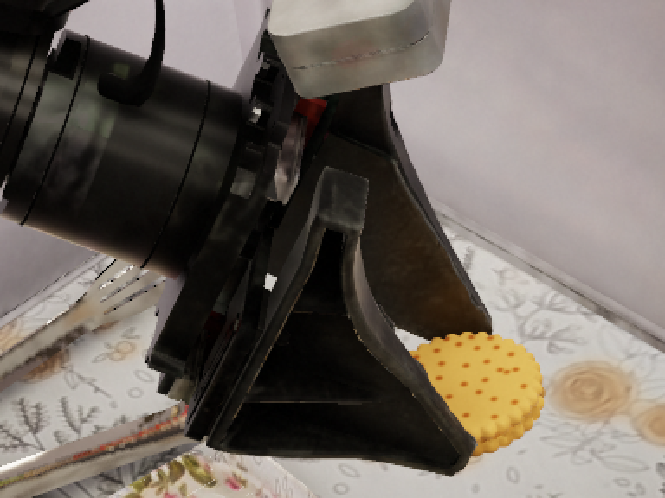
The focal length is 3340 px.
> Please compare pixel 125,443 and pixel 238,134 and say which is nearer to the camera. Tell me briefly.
Comparing pixel 125,443 and pixel 238,134, the smaller distance from the camera belongs to pixel 238,134.
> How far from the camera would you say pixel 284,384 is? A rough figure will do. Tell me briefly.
Pixel 284,384 sits 95 cm from the camera.
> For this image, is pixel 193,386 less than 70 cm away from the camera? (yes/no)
no
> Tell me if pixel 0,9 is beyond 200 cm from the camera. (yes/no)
no
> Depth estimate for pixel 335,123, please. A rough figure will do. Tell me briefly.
The distance from the camera to pixel 335,123 is 98 cm.
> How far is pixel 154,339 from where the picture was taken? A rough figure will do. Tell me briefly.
The distance between the lens and pixel 154,339 is 95 cm.
